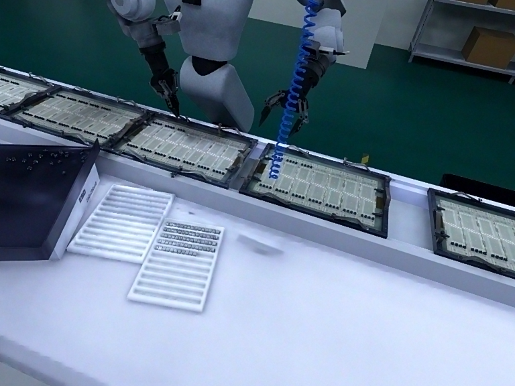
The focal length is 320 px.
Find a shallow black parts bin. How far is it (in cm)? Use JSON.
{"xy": [37, 191], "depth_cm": 71.3}
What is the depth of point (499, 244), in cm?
75.4
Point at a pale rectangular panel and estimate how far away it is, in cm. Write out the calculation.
Location: (138, 143)
Opposite edges: (136, 134), (233, 162)
Size in the image = √((233 − 136)² + (162 − 134)²) = 101 px
Real size ≈ 30.5 cm
Distance from the camera = focal length × real size ÷ size in the image = 320 × 30.5 ÷ 101 = 96.6 cm
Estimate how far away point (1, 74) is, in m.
1.14
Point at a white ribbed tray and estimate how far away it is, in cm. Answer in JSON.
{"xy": [137, 210], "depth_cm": 78.7}
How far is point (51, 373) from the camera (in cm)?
51.1
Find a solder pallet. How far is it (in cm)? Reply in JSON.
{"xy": [435, 197], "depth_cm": 86.8}
